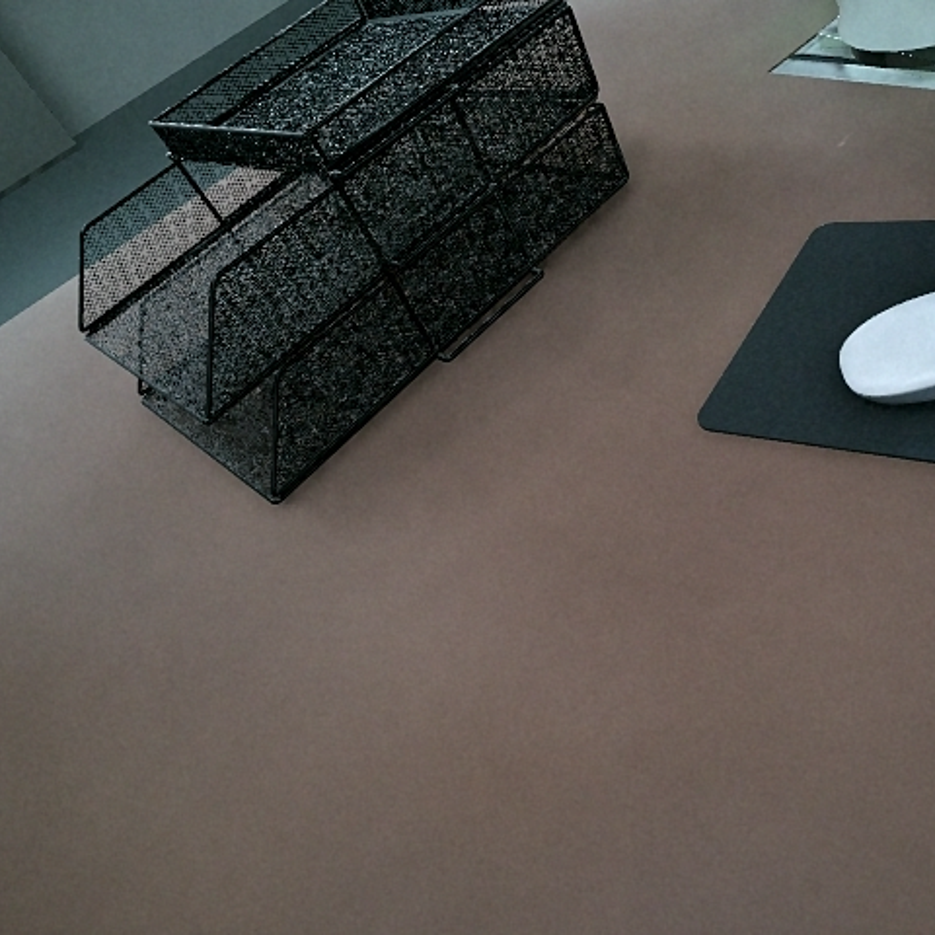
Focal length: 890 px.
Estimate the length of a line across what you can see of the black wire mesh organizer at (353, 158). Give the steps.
Physical size: about 35.6 cm
Edge pixels: (136, 377), (574, 14)
Apparent size = sqrt((574 - 136)^2 + (377 - 14)^2) = 569 px
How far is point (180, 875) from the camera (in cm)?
37.1
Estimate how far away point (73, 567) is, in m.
0.574
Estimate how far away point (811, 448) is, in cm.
39.6
